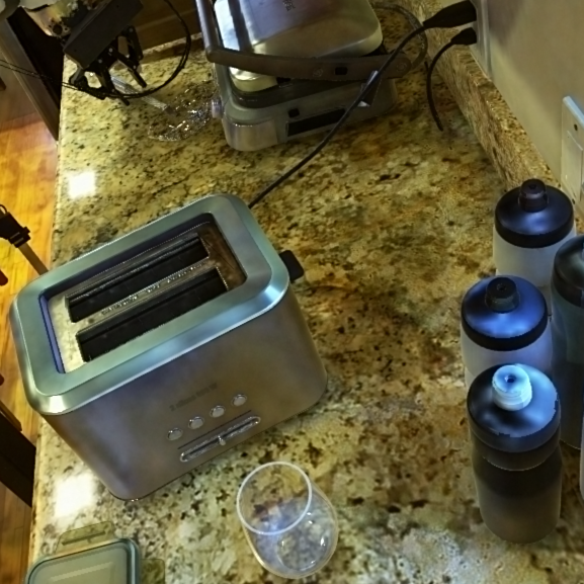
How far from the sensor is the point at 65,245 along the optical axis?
3.678 ft

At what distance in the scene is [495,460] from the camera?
566 millimetres

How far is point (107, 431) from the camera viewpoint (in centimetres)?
70.6

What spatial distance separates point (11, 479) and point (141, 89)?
731mm

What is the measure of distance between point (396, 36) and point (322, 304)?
57.2cm

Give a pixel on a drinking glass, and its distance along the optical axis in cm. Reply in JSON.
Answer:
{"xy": [287, 518], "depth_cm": 74.6}

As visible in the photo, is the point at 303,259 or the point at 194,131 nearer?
the point at 303,259

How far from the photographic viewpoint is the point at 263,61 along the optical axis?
100.7 cm

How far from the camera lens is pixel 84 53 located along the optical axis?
1094 mm

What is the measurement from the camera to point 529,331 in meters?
0.570

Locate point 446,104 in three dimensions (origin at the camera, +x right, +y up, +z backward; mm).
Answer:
(229, 277, -1113)

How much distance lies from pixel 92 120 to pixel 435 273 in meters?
0.717

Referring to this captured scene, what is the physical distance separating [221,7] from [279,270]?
65.9 cm

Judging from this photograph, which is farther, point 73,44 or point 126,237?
point 73,44

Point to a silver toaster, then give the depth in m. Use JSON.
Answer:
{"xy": [115, 362], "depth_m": 0.678}

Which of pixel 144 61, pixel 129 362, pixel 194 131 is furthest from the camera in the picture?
pixel 144 61

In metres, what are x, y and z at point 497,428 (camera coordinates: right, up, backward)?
(0.147, -0.097, -0.540)

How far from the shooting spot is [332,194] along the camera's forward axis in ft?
3.437

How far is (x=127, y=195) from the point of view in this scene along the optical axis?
1161 millimetres
